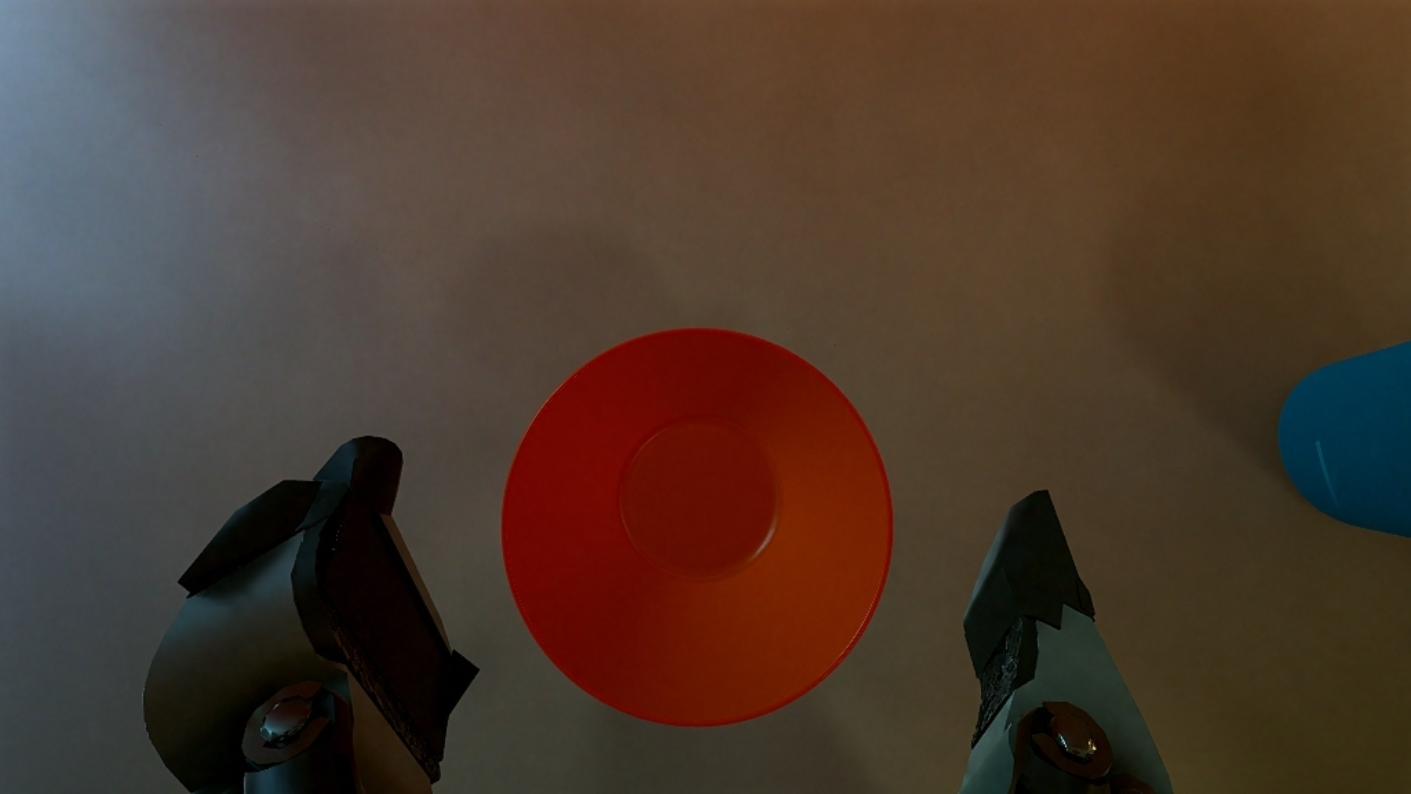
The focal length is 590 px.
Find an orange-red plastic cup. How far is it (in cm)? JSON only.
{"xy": [757, 575], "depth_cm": 18.5}
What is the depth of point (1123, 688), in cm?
8.5
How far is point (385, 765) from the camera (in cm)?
7.8
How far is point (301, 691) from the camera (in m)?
0.068
